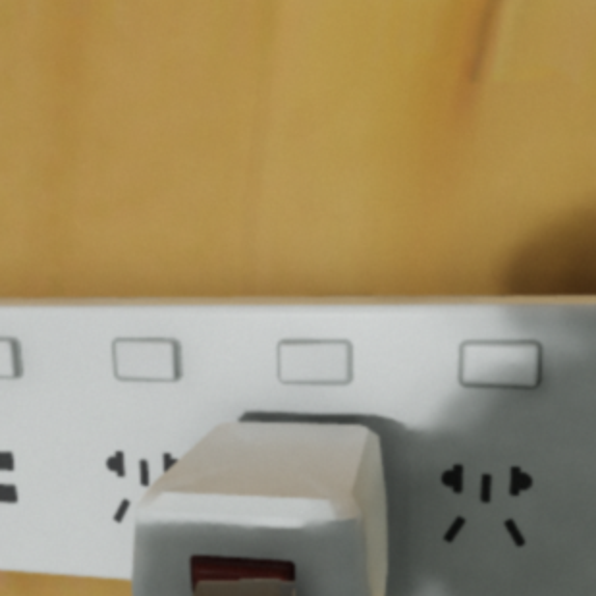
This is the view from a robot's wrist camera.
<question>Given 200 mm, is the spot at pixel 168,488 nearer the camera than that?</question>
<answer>Yes</answer>
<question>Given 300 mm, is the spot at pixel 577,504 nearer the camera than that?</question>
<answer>Yes</answer>
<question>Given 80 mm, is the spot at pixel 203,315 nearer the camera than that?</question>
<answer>No</answer>
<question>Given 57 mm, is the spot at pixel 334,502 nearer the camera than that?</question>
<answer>No</answer>
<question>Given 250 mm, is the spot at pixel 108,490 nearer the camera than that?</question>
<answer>Yes</answer>
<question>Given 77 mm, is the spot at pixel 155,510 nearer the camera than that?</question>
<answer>No</answer>
